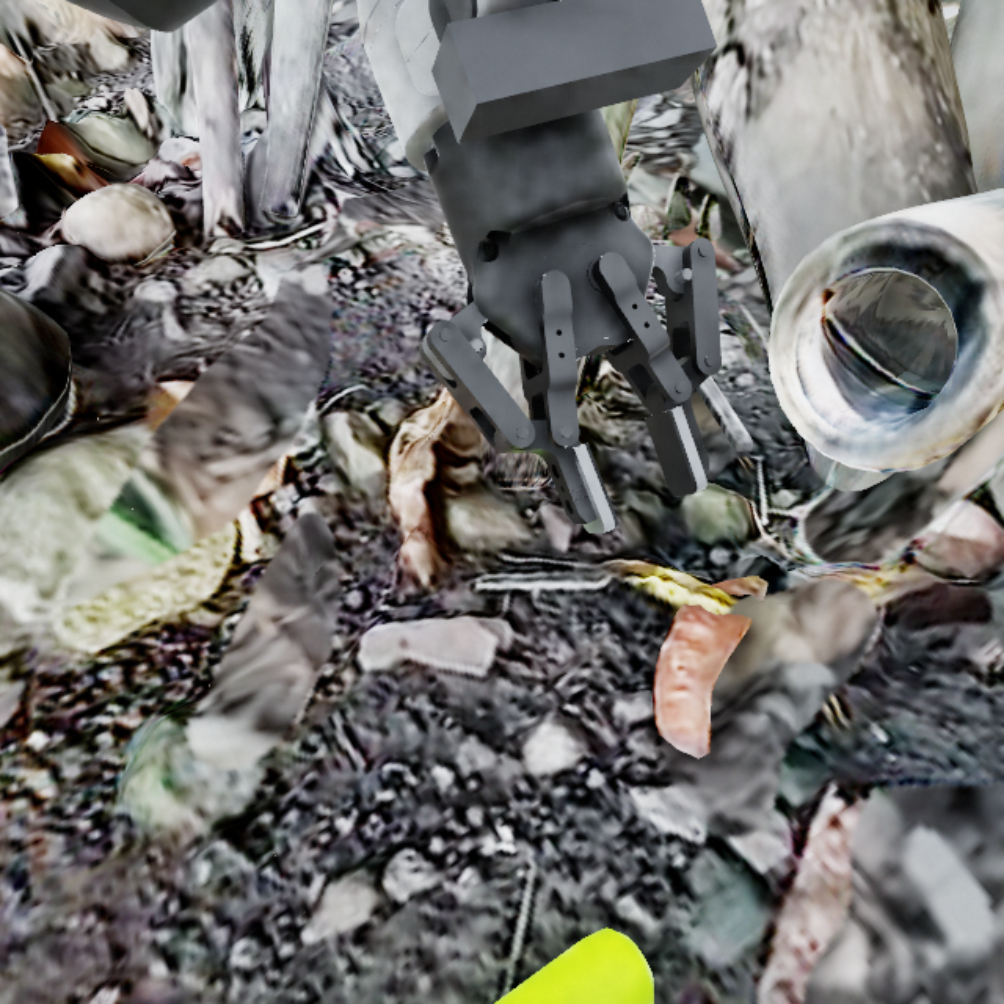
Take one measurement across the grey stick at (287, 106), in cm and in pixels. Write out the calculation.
Physical size ~ 3.2 cm
Edges: (268, 105), (314, 109)
Size in pixels = sqrt((314 - 268)**2 + (109 - 105)**2) = 46 px
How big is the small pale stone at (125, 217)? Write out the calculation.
Physical size ~ 5.6 cm
Edges: (92, 251), (151, 192)
Size in pixels = sqrt((151 - 92)**2 + (251 - 192)**2) = 83 px
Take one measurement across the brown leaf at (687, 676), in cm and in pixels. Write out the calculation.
Physical size ~ 2.7 cm
Edges: (655, 666), (715, 685)
Size in pixels = sqrt((715 - 655)**2 + (685 - 666)**2) = 63 px
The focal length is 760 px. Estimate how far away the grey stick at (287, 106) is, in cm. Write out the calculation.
Distance from the camera = focal length * physical size / size in pixels = 760 * 3.2 / 46 = 52.9 cm
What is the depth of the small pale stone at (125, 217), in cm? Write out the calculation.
Distance from the camera = focal length * physical size / size in pixels = 760 * 5.6 / 83 = 51.3 cm
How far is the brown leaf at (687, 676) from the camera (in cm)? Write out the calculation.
Distance from the camera = focal length * physical size / size in pixels = 760 * 2.7 / 63 = 32.6 cm
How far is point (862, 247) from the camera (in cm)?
25.0
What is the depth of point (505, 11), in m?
0.233
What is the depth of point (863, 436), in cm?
26.9
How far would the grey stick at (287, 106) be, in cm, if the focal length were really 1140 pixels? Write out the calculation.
Distance from the camera = focal length * physical size / size in pixels = 1140 * 3.2 / 46 = 79.3 cm
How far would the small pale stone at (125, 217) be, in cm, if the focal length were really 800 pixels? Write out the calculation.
Distance from the camera = focal length * physical size / size in pixels = 800 * 5.6 / 83 = 54.0 cm
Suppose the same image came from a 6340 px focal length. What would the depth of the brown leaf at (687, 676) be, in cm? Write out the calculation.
Distance from the camera = focal length * physical size / size in pixels = 6340 * 2.7 / 63 = 271.7 cm
